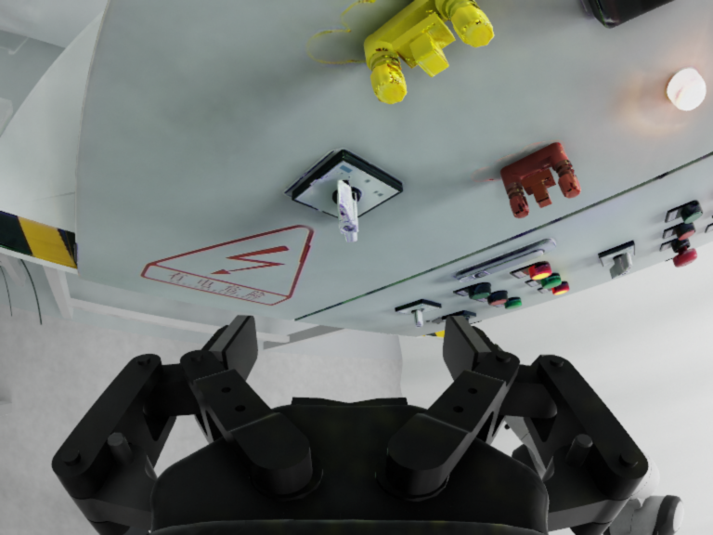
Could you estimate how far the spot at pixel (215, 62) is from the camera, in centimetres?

I'd say 11.2 centimeters.

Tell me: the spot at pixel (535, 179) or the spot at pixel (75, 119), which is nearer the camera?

The nearer one is the spot at pixel (535, 179).

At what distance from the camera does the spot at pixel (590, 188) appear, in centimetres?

It's about 21.0 centimeters away.

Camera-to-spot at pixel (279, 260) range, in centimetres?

30.5 centimeters from the camera.

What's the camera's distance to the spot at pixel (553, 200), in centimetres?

About 22.7 centimeters.

